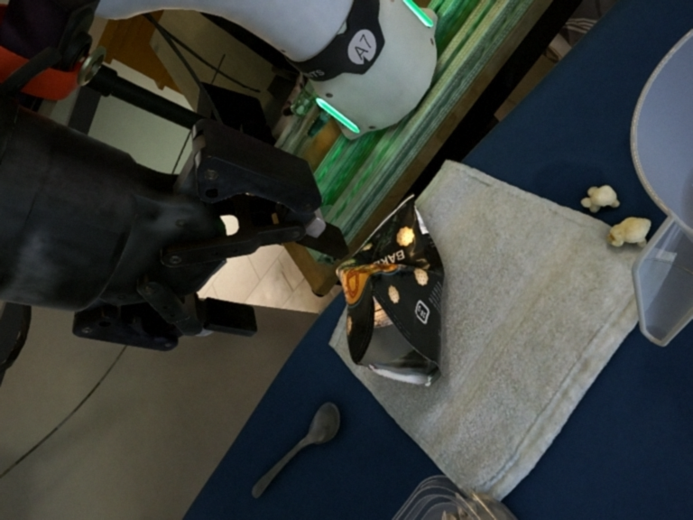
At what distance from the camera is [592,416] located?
0.923 feet

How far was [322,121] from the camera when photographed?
558 millimetres

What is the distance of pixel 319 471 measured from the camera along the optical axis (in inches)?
16.74

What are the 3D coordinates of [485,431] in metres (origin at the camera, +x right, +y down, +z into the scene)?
(0.111, 0.136, 0.322)

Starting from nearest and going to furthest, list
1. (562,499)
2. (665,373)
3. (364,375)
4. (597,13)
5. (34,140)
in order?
1. (34,140)
2. (665,373)
3. (562,499)
4. (364,375)
5. (597,13)

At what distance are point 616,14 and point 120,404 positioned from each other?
0.965m

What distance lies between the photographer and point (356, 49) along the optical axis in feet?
1.405

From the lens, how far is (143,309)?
253mm

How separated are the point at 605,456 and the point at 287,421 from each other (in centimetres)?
32.0

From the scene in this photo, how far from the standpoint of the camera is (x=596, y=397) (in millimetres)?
282

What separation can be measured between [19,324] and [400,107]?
0.585m

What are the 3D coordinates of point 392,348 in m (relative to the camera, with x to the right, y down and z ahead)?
(0.040, 0.078, 0.358)

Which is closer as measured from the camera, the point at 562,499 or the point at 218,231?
the point at 218,231

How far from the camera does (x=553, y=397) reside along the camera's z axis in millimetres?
296

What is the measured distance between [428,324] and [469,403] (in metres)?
0.074

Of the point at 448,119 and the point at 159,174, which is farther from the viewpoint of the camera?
the point at 448,119

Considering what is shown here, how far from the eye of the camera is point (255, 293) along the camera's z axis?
6.644 feet
